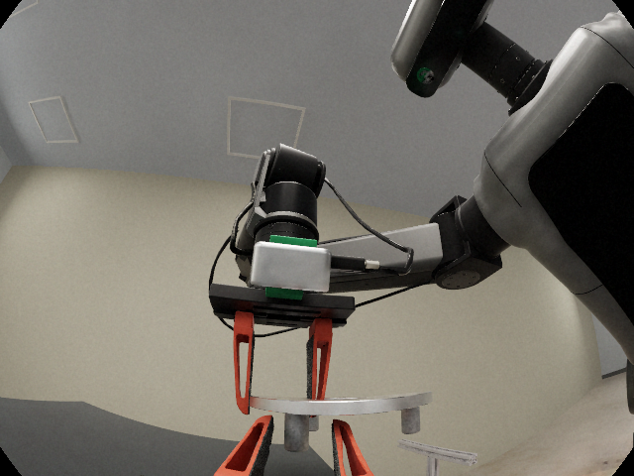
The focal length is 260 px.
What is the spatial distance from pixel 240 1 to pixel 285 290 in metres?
1.853

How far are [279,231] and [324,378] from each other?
12.0 centimetres

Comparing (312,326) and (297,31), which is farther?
(297,31)

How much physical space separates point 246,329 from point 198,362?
1956mm

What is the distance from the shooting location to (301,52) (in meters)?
1.473

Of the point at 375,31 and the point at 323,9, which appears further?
the point at 375,31

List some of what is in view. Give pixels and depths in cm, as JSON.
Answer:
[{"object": "silver carrier plate", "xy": [295, 408], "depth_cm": 12.0}]

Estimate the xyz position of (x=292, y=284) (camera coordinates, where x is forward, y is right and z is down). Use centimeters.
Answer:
(13.1, -1.2, 2.3)

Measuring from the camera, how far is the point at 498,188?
22.9cm

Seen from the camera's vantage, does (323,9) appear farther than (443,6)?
Yes

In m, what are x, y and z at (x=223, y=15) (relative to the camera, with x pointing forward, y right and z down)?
(1.190, -0.610, -1.449)

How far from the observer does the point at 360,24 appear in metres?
1.280

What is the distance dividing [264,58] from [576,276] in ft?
6.436

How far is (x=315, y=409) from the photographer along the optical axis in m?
0.117

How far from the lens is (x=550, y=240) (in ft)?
0.643

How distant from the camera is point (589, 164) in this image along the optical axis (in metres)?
0.133

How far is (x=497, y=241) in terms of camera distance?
27.4 cm

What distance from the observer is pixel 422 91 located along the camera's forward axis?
25.0 centimetres
